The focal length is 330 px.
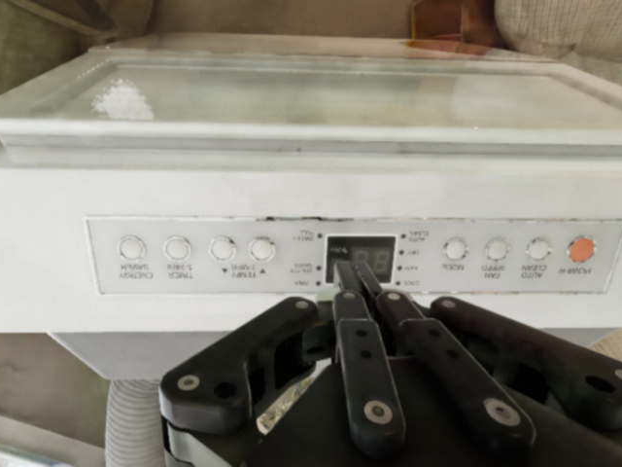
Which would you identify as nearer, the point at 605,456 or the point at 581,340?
the point at 605,456

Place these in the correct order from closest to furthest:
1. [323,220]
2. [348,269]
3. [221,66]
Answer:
[348,269]
[323,220]
[221,66]

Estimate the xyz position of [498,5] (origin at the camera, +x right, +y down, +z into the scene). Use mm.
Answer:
(272, -333, 493)

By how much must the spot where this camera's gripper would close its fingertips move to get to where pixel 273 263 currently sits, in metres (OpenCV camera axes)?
(-0.042, -0.006, 0.022)

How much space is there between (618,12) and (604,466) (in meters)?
0.64

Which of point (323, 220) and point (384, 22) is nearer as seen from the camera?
point (323, 220)

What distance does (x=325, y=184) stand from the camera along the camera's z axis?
0.18 m

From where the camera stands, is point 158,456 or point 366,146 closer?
point 366,146

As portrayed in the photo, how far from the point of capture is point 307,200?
184 millimetres

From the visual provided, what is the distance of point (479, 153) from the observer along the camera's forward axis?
0.20m

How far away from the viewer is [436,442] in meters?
0.07

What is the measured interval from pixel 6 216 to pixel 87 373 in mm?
1154

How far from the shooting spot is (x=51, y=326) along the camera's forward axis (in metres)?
0.19

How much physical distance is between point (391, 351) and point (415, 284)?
8.6 cm

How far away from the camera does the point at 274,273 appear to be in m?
0.20

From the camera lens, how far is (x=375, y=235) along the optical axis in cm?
19.3

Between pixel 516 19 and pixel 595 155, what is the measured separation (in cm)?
37.9

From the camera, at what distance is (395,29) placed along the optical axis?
0.84 metres

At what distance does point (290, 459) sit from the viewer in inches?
2.56

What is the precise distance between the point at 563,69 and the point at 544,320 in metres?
0.23

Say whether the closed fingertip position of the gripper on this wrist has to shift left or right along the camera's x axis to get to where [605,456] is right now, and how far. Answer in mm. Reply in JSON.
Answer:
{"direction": "right", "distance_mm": 40}

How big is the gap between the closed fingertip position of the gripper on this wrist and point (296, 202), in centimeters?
5.1

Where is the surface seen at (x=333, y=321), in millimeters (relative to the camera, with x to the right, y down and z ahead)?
(8, 31, 118)

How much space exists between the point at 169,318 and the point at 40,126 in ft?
0.41

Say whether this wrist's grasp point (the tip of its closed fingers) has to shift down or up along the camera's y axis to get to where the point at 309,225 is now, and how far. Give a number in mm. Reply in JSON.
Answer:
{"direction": "up", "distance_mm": 28}

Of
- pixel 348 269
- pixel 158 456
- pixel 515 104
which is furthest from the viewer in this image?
pixel 158 456

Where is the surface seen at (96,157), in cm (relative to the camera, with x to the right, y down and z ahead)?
(-11.9, -4.2, 17.9)
